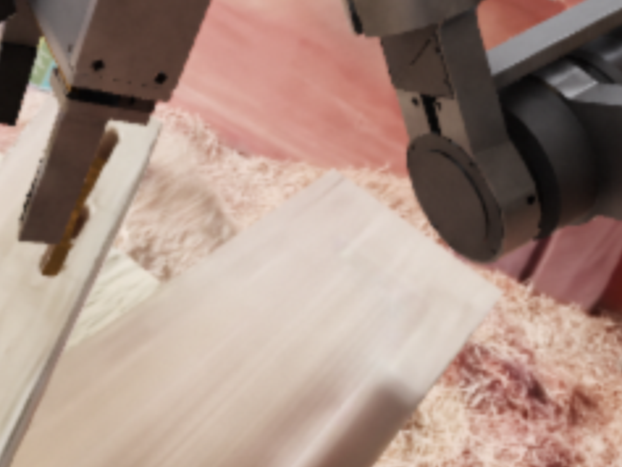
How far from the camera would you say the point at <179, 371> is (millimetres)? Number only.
531
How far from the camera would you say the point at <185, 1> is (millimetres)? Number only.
334
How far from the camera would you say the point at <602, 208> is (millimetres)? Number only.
469
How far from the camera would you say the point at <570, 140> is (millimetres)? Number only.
449
